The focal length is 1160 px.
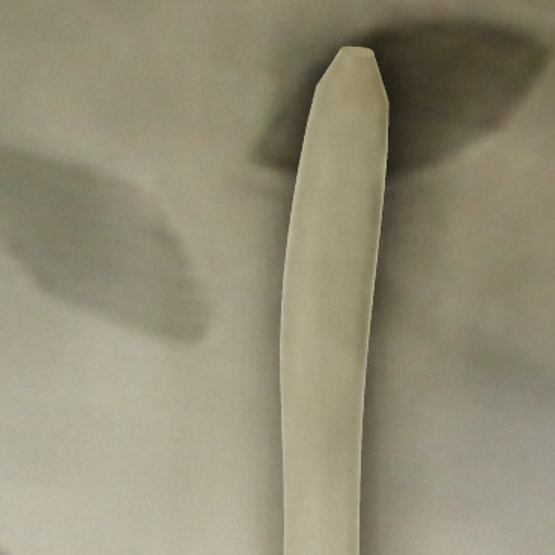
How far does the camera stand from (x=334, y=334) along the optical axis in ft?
0.37

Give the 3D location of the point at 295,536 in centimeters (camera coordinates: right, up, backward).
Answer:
(0.2, -2.8, -12.7)

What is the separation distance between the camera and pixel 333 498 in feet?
0.41

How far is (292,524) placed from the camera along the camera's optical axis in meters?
0.13

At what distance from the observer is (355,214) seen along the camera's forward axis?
0.11 meters

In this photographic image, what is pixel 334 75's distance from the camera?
0.10m

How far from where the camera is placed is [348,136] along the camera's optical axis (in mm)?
105

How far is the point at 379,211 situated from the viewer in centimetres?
11.0

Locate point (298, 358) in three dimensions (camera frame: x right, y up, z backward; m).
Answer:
(0.002, -0.008, -0.115)

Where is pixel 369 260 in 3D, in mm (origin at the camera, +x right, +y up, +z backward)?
(9, 2, -111)

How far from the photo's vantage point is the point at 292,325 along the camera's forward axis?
11.4 cm

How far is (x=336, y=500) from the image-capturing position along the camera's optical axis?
0.12m

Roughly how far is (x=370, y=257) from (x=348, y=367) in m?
0.01
